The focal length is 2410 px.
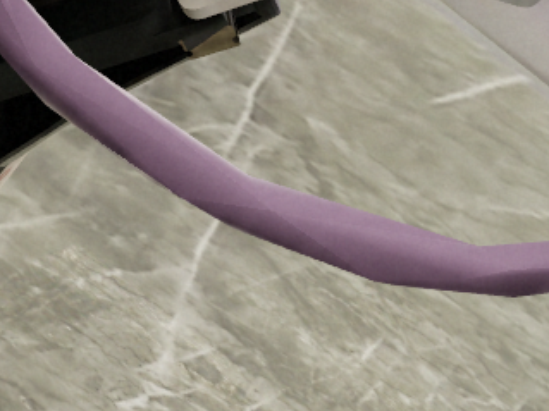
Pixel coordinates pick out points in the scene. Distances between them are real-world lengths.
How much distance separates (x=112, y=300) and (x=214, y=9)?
0.35m

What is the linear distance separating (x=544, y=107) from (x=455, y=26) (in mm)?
48

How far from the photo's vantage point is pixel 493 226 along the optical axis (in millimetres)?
876

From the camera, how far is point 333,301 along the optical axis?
0.79m

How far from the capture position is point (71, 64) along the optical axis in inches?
11.25

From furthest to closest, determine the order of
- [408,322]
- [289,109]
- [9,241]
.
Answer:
1. [289,109]
2. [408,322]
3. [9,241]

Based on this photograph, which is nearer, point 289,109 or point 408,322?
point 408,322

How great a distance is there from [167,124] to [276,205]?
1.7 centimetres

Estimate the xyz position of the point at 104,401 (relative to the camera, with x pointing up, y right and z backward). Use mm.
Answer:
(-57, -50, -700)

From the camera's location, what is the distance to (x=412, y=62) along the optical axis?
0.93 meters

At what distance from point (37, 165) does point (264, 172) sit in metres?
0.10

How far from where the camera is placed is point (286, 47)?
88.6 centimetres

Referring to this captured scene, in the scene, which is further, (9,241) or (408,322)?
(408,322)

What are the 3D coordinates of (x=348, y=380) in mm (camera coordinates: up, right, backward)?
(-56, 24, -768)

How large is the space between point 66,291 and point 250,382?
0.06 meters

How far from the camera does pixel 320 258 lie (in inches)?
11.70

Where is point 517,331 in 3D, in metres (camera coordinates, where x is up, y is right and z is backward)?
(-0.044, 0.084, -0.837)

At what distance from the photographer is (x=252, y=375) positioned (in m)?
0.74

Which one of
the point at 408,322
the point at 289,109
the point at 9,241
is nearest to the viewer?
the point at 9,241

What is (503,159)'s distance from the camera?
0.91 m

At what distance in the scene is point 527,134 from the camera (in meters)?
0.93

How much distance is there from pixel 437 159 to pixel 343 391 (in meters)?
0.15
